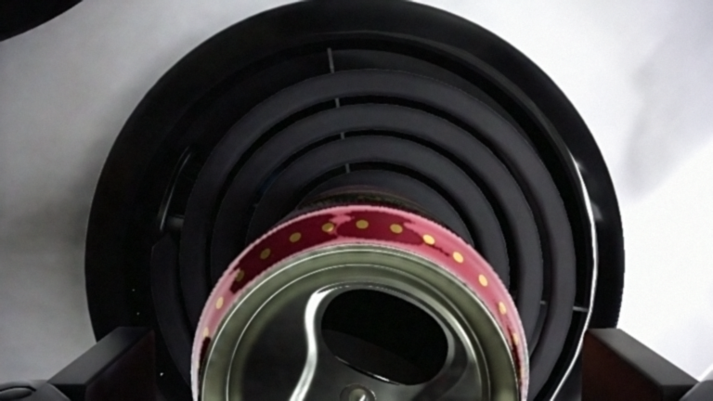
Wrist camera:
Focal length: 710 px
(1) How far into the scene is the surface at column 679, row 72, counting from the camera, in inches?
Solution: 9.8 inches.
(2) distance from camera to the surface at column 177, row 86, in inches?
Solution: 9.5 inches.
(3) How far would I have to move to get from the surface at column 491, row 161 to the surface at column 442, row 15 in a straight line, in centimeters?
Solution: 5.3 centimeters.
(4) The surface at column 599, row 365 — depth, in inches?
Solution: 5.1 inches.
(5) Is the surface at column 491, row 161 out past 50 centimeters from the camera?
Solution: Nope.
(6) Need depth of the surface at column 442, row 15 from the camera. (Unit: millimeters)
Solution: 243 millimeters.
